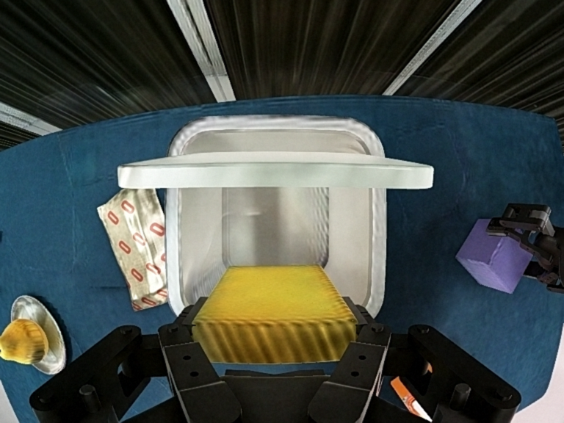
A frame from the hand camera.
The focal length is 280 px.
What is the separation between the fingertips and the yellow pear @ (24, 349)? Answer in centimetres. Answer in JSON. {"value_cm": 40.7}
